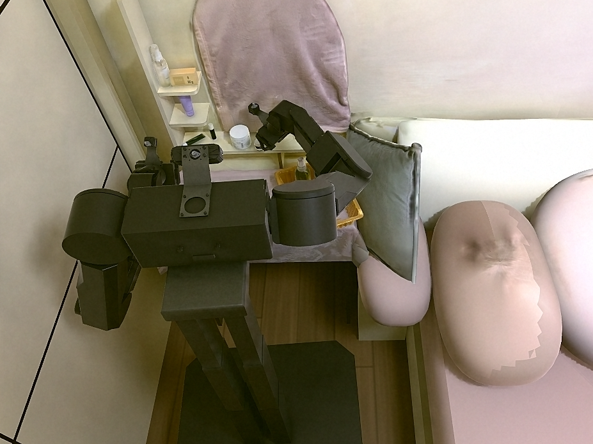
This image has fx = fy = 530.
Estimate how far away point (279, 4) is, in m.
1.42
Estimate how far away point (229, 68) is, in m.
1.58
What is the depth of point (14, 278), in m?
1.22
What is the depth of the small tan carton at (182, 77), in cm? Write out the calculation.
Actual size ≈ 8.0 cm
Edges: (169, 78), (197, 76)
Apparent size = √((197 − 169)² + (78 − 76)²) = 28 px
Depth = focal length × actual size / apparent size = 530 × 8.0 / 28 = 151.4 cm
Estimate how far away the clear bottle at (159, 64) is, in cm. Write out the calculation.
Actual size ≈ 13.5 cm
Edges: (153, 44), (167, 87)
Apparent size = √((167 − 153)² + (87 − 44)²) = 45 px
Depth = focal length × actual size / apparent size = 530 × 13.5 / 45 = 159.0 cm
